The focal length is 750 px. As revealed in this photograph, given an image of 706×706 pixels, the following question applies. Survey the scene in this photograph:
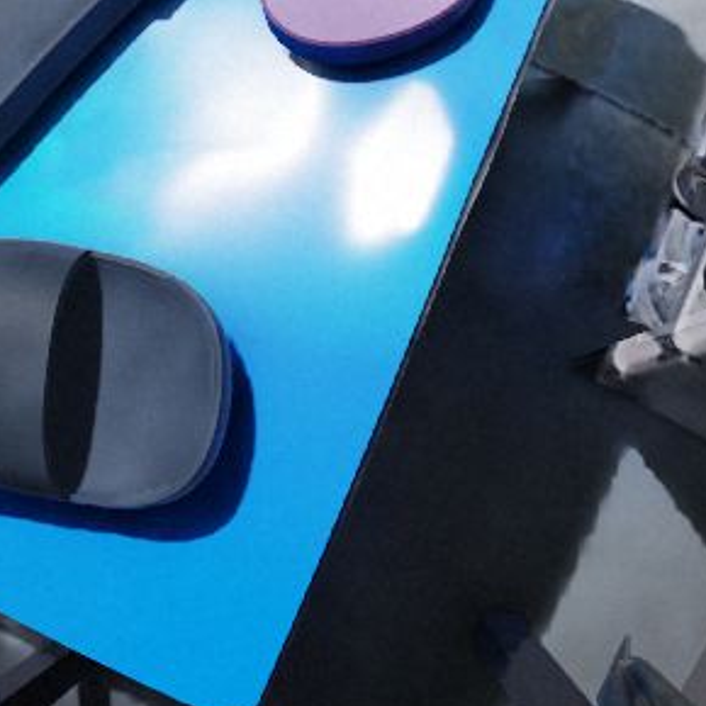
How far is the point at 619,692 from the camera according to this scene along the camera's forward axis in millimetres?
94

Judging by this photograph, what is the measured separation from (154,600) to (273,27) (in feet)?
0.797

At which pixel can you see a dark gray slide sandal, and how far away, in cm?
[18, 361], 24.1 cm

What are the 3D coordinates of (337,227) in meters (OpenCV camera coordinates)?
(-0.006, -0.050, 0.297)

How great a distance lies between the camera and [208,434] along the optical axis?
0.841ft

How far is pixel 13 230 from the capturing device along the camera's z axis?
11.80 inches

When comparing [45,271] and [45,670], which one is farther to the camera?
[45,670]

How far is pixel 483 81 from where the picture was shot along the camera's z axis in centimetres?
30.4

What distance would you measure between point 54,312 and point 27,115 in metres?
0.115

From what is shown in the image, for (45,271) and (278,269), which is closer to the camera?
(45,271)

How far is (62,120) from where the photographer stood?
12.01 inches

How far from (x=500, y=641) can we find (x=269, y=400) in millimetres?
711

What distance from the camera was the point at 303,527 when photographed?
0.284 meters

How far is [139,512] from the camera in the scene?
0.935 feet

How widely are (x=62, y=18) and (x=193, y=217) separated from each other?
0.368 ft

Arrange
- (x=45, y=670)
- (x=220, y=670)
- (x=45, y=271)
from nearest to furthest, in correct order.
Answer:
(x=45, y=271) < (x=220, y=670) < (x=45, y=670)

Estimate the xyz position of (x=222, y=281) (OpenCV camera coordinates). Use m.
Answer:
(-0.052, -0.029, 0.295)

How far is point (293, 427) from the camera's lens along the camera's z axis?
28.8 cm
